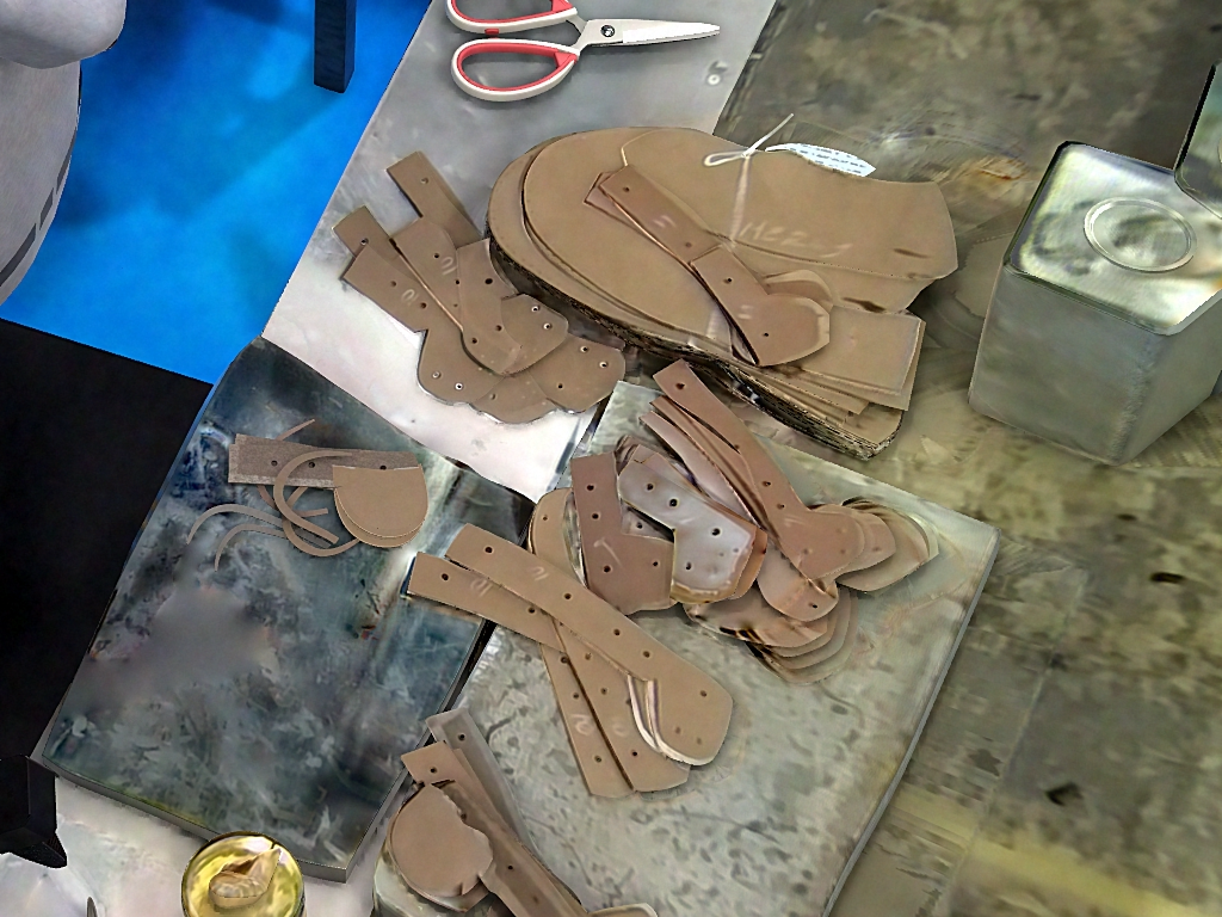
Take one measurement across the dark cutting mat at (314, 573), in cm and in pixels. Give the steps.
Actual size: about 34.8 cm
Endpoints: (186, 830), (390, 422)
Apparent size = sqrt((390 - 186)^2 + (830 - 422)^2) = 456 px
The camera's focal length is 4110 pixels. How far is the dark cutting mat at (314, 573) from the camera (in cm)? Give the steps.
Distance from the camera = focal length * actual size / apparent size = 4110 * 34.8 / 456 = 313.7 cm
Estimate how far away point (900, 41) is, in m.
3.265
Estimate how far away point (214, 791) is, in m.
2.911
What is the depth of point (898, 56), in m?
3.259
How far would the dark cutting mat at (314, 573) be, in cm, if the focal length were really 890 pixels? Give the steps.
Distance from the camera = focal length * actual size / apparent size = 890 * 34.8 / 456 = 67.9 cm
